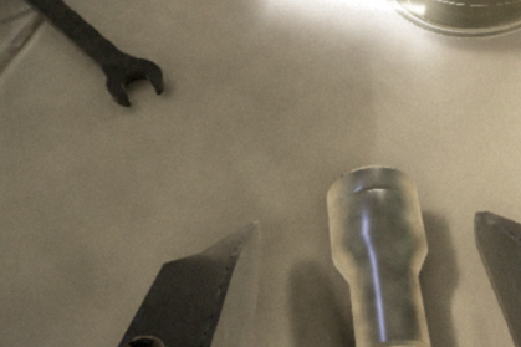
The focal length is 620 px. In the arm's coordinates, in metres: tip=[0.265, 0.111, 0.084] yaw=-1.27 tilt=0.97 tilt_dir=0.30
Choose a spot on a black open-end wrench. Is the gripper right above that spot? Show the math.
Black open-end wrench: pixel (126, 65)
Spot straight below the gripper: (367, 246)
Gap right in the image: about -0.069 m
Gap up in the image: about 0.068 m
Image right, in the arm's axes = (cos(yaw), sin(yaw)) = (cos(-1.27), sin(-1.27)) = (0.296, -0.955)
Image up, in the arm's axes = (-sin(yaw), cos(yaw)) = (0.955, 0.296)
Move = gap right * image right + gap up * image up = -0.069 * (0.296, -0.955) + 0.068 * (0.955, 0.296) = (0.045, 0.086) m
Goal = tip + move = (0.265, 0.111) + (0.045, 0.086) = (0.310, 0.197) m
Length of the move = sqrt(0.045^2 + 0.086^2) = 0.097 m
Lined up (within 0.02 m)? 0.097 >= 0.02, so no
